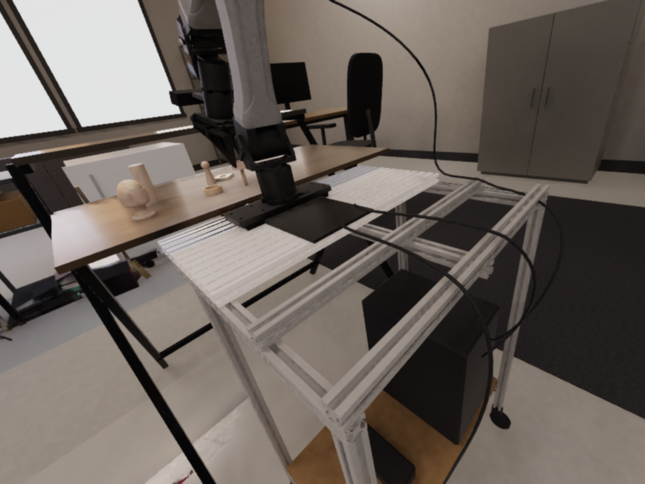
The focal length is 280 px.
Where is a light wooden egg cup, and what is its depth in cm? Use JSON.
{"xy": [131, 200], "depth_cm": 52.8}
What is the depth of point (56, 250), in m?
0.47
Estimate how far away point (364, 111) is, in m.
2.16
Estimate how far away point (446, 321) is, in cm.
55.2
